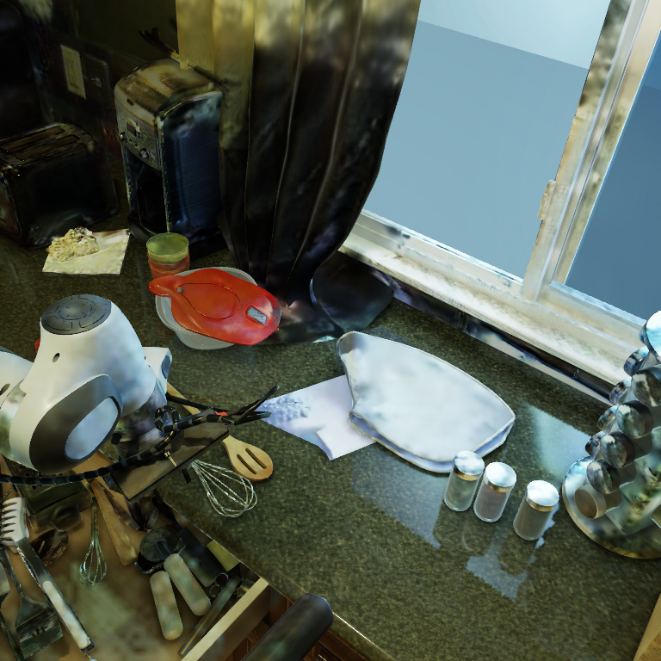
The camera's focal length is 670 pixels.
**Question:** what depth is point (454, 367) at
(Unit: millimeters)
**Answer:** The camera is 1201 millimeters from point (454, 367).

**Question:** I'm checking: the cream handled utensil at (169, 617) further than 400 millimeters from the camera? Answer yes or no.
**Answer:** yes

**Question:** Could you work out the distance between the cream handled utensil at (169, 617) and point (142, 458)? (Unit: millimeters)
**Answer:** It comes to 387 millimeters.

**Question:** please estimate depth for the flat white slab at (415, 401)
(Unit: millimeters)
**Answer:** It's roughly 1152 millimeters from the lens.

**Question:** Please identify which of point (197, 152) and point (418, 439) is nearest the camera.
**Answer:** Looks like point (418, 439).

**Question:** Is it the red rounded slab at (230, 299) or point (142, 458) that's closer to the camera?
**Answer:** The closer one is point (142, 458).

